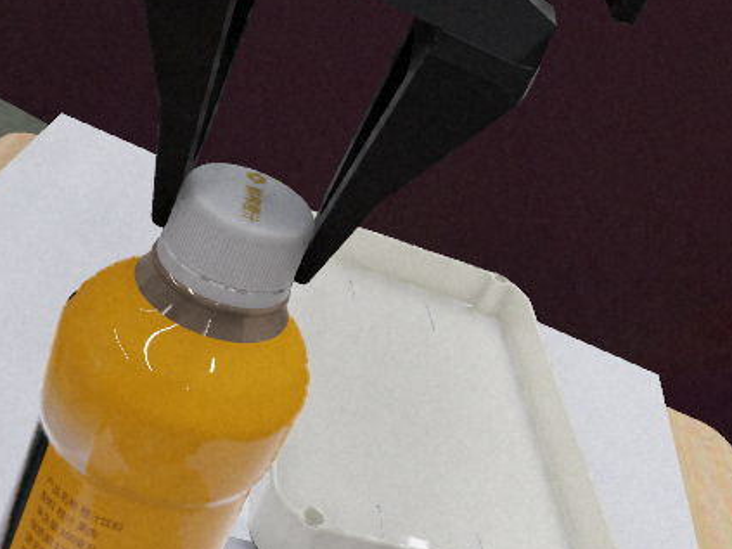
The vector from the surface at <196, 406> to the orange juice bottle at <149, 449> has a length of 14 mm.
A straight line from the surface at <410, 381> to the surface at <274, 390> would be 484 mm long.
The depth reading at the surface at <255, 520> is 573 mm.
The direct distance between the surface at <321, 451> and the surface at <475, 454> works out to 108 mm.
